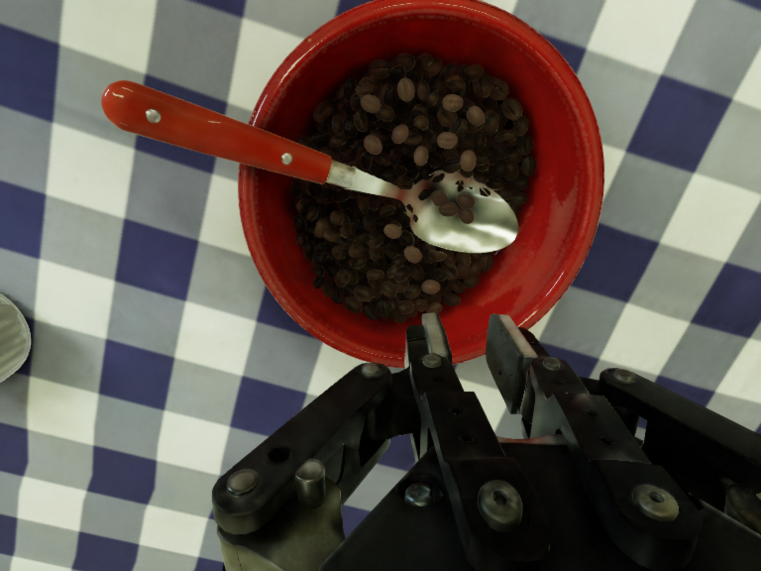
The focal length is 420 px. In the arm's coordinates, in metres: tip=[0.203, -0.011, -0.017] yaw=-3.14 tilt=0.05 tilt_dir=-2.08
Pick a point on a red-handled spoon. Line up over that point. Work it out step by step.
Red-handled spoon: pixel (159, 113)
Going straight down, the gripper lands at: (438, 285)
Gap right in the picture ≈ -0.115 m
Gap up in the picture ≈ 0.081 m
Picture right, in the arm's axes = (cos(yaw), sin(yaw)) = (cos(-3.14), sin(-3.14)) = (-1.000, -0.002)
Picture up, in the arm's axes = (-sin(yaw), cos(yaw)) = (0.002, -1.000)
Move = gap right × picture right + gap up × picture up = -0.115 × (-1.000, -0.002) + 0.081 × (0.002, -1.000) = (0.115, -0.081) m
Goal = tip + move = (0.203, -0.011) + (0.115, -0.081) = (0.318, -0.092) m
Distance to move = √(0.115² + (-0.081)²) = 0.141 m
Lined up before moving (within 0.02 m)? 0.141 ≥ 0.02, so no
